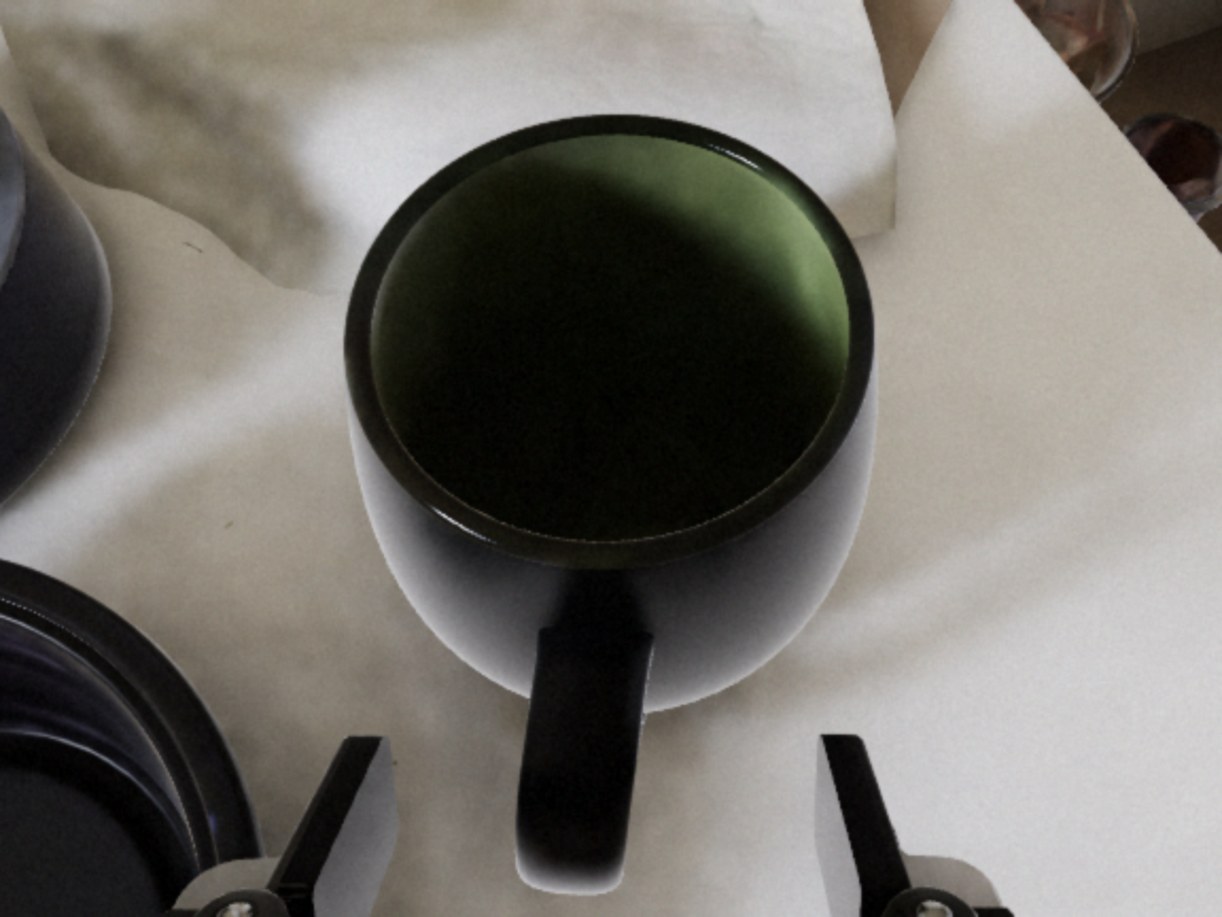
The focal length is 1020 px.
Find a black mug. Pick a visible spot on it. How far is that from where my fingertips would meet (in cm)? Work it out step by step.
Where the fingertips would meet: pixel (608, 752), depth ≈ 17.9 cm
Black mug: pixel (686, 404), depth ≈ 26.6 cm
Ahead = object depth - fingertip depth = 26.6 - 17.9 = 8.7 cm
Right of the fingertips ≈ 1.5 cm
Down from the fingertips ≈ -6.6 cm
Distance = √(ahead² + right² + down²) = √(8.7² + 1.5² + (-6.6)²) = 11.0 cm
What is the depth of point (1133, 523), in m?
0.273
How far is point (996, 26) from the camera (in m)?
0.353
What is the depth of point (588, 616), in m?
0.162
